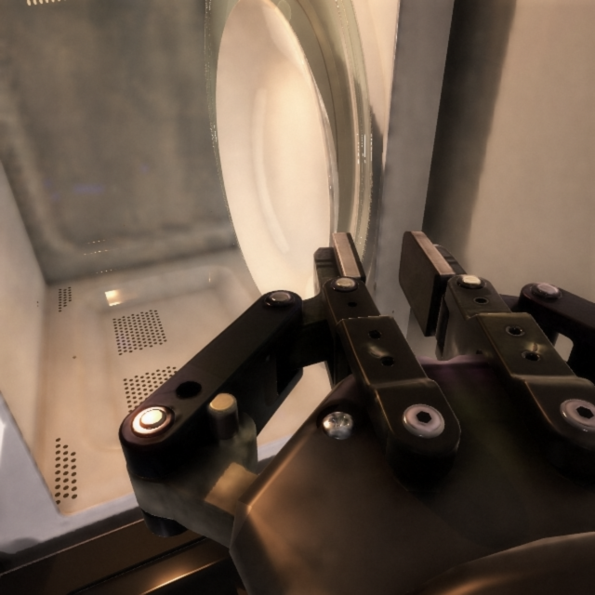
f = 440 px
Q1. Is the surface at x=430, y=252 in excess of 10 centimetres from the lens?
A1. Yes.

Q2. Is the surface at x=49, y=399 in excess of 60 centimetres from the lens?
A2. No.

Q3. Is the surface at x=215, y=585 in excess of 8.7 centimetres from the lens?
A3. Yes.

Q4. Is the surface at x=51, y=218 in excess of 60 centimetres from the lens?
A4. No.

Q5. Is the surface at x=502, y=355 in excess of 4.6 centimetres from the lens?
A5. Yes.

Q6. Is the surface at x=289, y=530 in excess of 10 centimetres from the lens?
A6. No.

